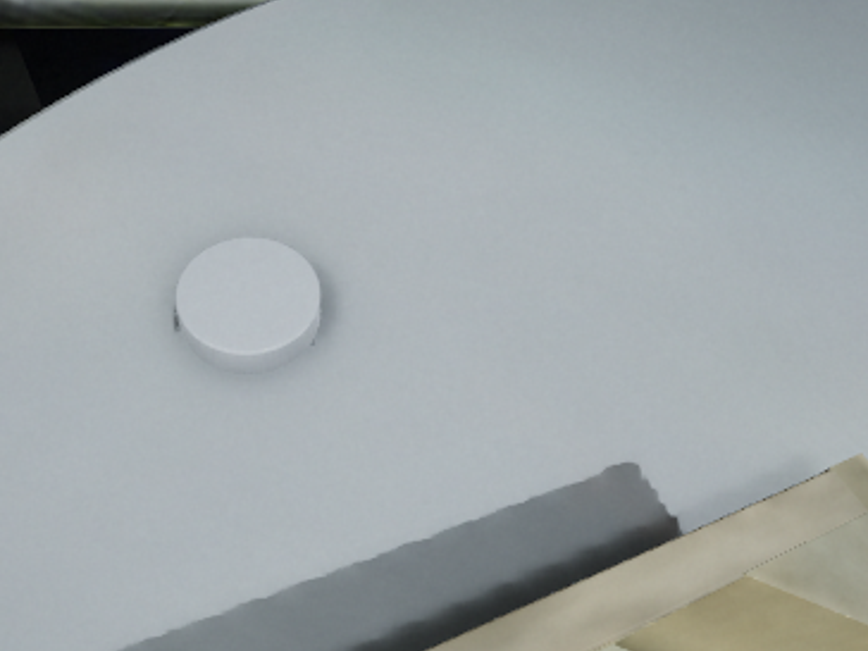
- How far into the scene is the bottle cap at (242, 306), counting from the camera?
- 189 millimeters
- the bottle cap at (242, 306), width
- 40 millimeters
